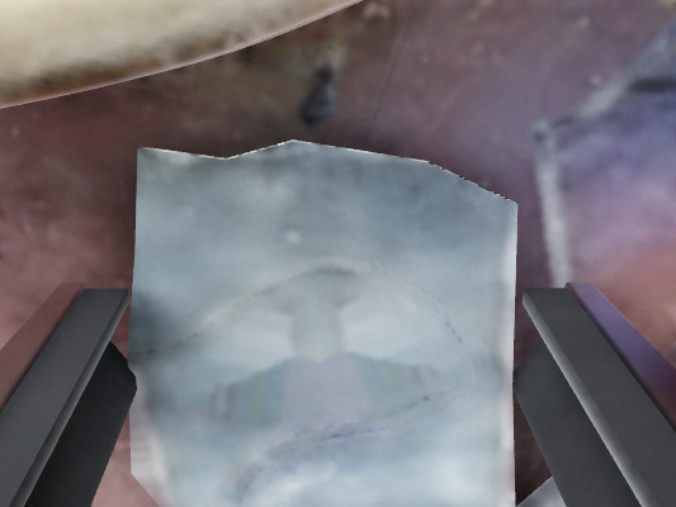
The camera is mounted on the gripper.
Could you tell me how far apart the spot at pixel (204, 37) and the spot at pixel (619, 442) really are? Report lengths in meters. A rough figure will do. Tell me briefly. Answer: Best guess: 0.07 m.
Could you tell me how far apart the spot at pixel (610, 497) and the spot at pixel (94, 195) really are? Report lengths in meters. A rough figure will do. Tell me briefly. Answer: Best guess: 0.10 m.
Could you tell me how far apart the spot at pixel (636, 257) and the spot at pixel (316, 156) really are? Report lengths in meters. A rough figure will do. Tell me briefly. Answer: Best guess: 0.07 m.
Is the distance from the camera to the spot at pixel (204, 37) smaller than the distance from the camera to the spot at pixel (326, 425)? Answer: Yep.
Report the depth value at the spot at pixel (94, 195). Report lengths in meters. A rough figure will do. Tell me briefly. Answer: Looks like 0.13 m.
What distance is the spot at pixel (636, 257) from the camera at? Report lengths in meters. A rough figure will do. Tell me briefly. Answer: Around 0.14 m.
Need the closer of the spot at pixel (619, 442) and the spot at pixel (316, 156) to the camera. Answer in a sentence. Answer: The spot at pixel (619, 442) is closer.
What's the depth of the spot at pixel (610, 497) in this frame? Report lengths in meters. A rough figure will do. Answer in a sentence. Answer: The depth is 0.09 m.
